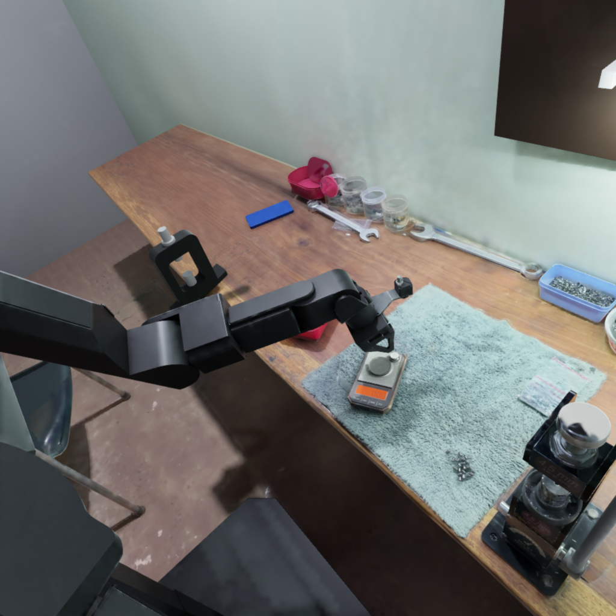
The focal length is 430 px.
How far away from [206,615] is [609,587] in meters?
0.76

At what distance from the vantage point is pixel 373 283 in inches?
42.59

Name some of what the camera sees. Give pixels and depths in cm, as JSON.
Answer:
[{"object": "blue plastic box", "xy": [598, 311], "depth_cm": 83.7}, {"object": "press lever", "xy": [575, 565], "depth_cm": 55.8}, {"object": "pale green towel", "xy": [480, 352], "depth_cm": 86.5}, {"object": "digital scale", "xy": [370, 385], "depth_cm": 85.2}, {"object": "steel wrench", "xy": [425, 236], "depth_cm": 114.5}]

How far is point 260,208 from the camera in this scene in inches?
57.25

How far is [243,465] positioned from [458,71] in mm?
1434

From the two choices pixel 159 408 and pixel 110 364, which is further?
pixel 159 408

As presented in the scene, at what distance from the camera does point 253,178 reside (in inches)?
63.62

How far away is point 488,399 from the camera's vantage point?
79.4 centimetres

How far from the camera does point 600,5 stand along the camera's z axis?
0.61 meters

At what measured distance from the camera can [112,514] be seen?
1.63 metres

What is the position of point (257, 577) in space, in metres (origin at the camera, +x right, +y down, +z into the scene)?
(-0.135, 0.717, 1.153)

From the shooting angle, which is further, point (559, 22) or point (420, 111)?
point (420, 111)

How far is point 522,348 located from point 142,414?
5.355 ft

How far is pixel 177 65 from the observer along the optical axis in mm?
1844

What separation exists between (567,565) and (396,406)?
344mm

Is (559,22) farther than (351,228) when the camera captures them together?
No

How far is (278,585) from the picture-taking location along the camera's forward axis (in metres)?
1.13

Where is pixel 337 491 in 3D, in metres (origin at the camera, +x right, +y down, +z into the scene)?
(0.101, 0.637, 1.499)
